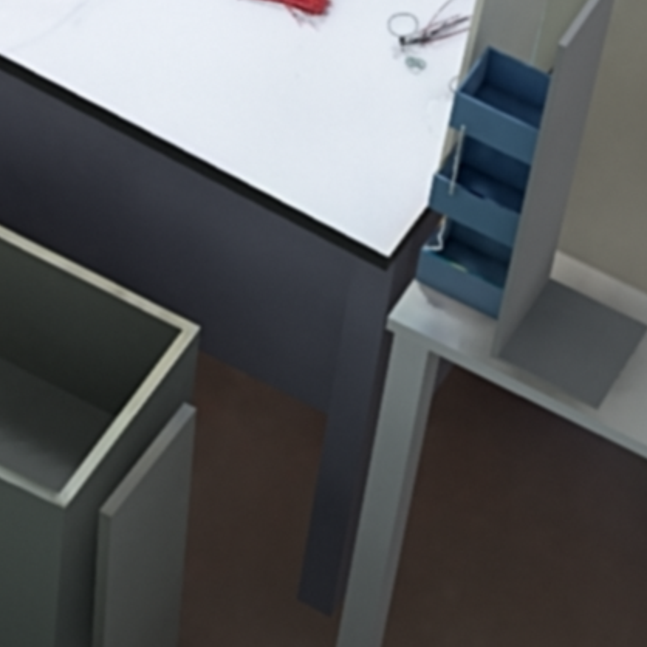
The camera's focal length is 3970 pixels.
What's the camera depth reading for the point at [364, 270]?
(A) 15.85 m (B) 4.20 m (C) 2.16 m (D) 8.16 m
(B) 4.20 m
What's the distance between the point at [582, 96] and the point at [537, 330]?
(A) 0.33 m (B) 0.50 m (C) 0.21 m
(A) 0.33 m
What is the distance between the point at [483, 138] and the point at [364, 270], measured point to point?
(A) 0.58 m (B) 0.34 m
(B) 0.34 m
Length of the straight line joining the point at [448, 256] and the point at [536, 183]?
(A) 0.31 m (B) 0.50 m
(A) 0.31 m
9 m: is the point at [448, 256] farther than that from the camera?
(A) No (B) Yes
(A) No
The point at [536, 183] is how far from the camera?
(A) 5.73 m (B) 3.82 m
(B) 3.82 m
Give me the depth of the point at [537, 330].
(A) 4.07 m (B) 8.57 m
(A) 4.07 m
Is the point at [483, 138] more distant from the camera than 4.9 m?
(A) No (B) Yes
(A) No
